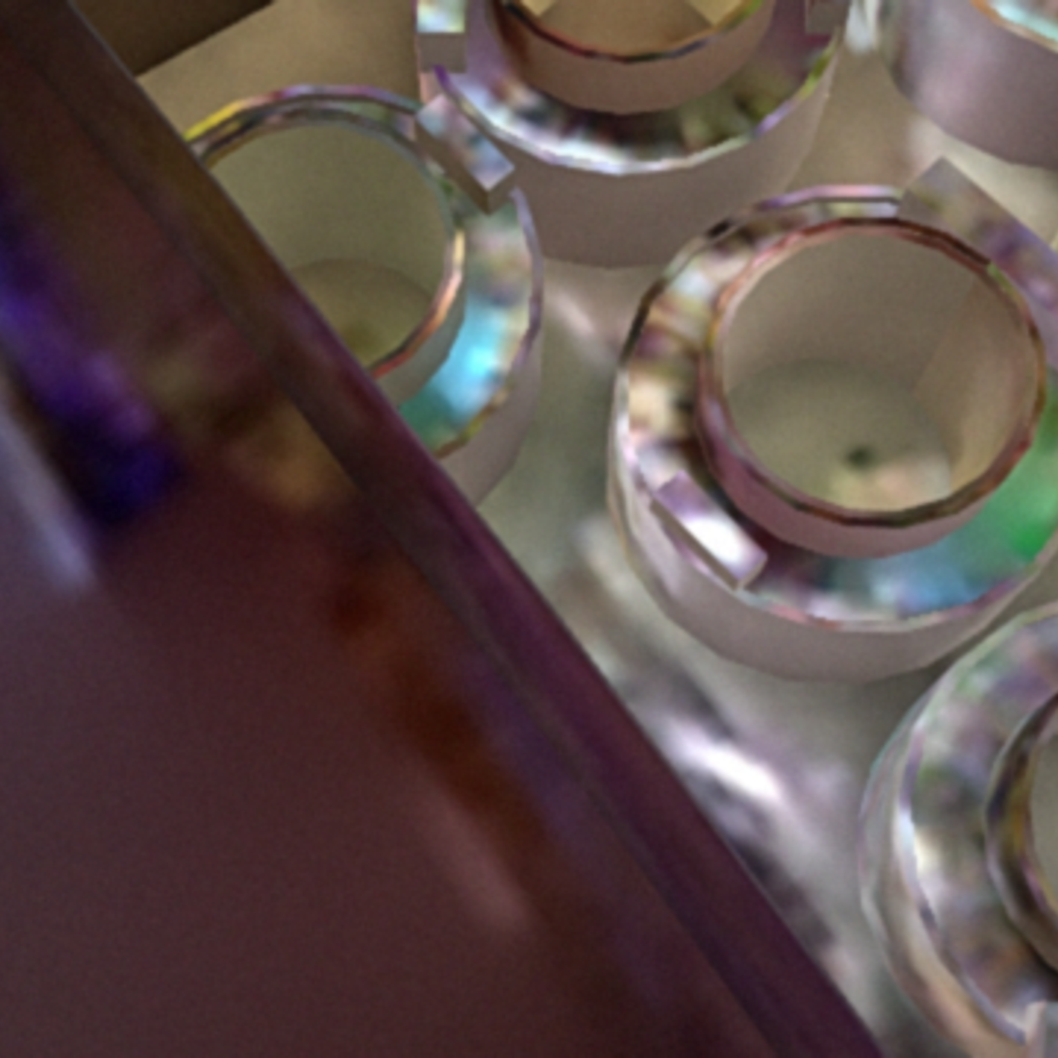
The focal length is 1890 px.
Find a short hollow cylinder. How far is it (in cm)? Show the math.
Position in the image: (718, 524)
Opposite edges: (677, 625), (1020, 223)
Span in pixels = √((1020 − 677)² + (625 − 223)²) = 528 px
True span ≈ 6.2 cm
Distance = focal length × true span ÷ span in pixels = 1890 × 6.2 ÷ 528 = 22.2 cm
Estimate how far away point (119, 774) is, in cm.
13.7
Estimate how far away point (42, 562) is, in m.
0.142
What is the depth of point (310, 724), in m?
0.134
